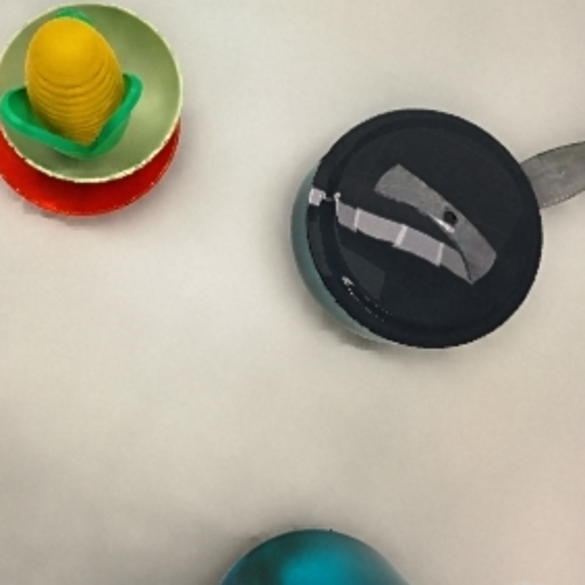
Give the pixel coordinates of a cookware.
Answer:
(451, 237)

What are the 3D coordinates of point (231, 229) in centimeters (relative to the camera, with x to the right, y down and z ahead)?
(-3.8, -3.6, 21.6)

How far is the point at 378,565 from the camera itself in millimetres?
212

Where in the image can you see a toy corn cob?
(81,75)

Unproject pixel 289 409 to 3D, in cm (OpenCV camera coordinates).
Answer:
(-1.0, 5.6, 22.8)

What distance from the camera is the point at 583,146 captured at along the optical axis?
0.248 meters

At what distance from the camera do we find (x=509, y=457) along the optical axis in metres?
0.265

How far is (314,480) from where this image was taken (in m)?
0.233

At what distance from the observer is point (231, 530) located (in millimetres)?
220

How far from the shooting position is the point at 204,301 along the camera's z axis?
213 millimetres

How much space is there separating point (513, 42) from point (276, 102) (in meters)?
0.143

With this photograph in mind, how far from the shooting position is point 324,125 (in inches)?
9.12

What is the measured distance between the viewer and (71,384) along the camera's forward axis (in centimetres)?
19.2
